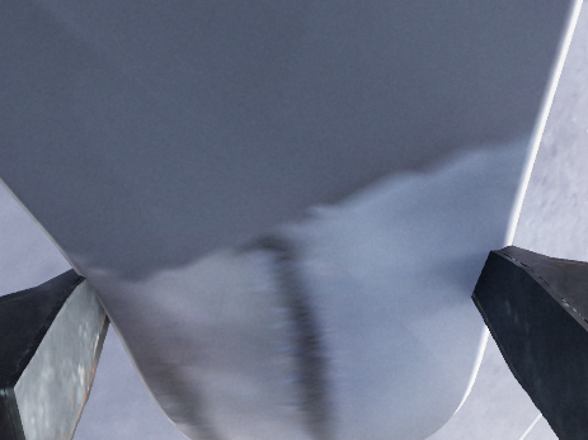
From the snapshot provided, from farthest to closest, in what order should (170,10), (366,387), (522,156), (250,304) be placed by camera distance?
(366,387) → (250,304) → (522,156) → (170,10)

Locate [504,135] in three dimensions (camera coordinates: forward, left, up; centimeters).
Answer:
(9.1, -3.1, 1.3)

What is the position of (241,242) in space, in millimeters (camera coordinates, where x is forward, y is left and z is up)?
(103, 9, -4)

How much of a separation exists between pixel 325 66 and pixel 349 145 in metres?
0.01

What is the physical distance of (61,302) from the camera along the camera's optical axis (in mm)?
93

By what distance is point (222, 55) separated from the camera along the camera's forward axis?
0.07 m

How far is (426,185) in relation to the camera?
0.10 meters

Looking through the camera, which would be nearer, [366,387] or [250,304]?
[250,304]

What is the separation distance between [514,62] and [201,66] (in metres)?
0.04

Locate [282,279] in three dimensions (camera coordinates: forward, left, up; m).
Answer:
(0.113, 0.002, -0.011)

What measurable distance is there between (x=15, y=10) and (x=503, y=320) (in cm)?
9.2

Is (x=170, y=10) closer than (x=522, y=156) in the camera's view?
Yes

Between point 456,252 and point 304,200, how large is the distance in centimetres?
3.4

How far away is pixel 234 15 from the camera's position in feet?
0.23

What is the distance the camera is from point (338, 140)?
88 mm

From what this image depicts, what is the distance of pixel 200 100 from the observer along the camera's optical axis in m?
0.08

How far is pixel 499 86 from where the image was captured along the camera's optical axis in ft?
0.28

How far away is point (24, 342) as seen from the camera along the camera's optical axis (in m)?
0.08

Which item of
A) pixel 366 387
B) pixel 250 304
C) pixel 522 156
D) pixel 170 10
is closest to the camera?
pixel 170 10

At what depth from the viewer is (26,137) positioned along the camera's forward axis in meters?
0.08

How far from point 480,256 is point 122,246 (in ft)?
0.22

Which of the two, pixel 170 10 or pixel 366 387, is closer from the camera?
pixel 170 10

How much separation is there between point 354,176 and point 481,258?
0.121ft
